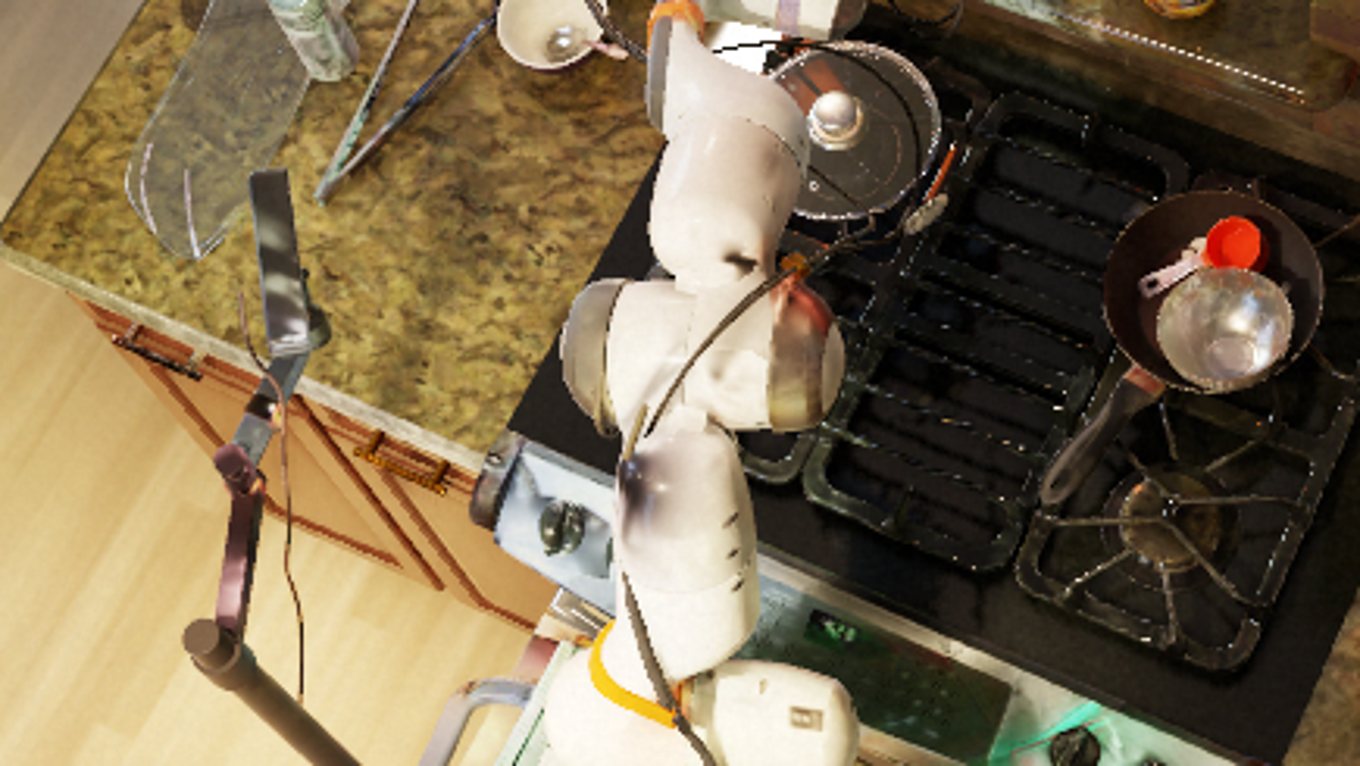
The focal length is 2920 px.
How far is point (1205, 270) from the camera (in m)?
2.703
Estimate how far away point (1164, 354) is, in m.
2.673
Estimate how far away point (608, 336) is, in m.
2.209
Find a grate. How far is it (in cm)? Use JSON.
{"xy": [1095, 361], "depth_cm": 269.9}
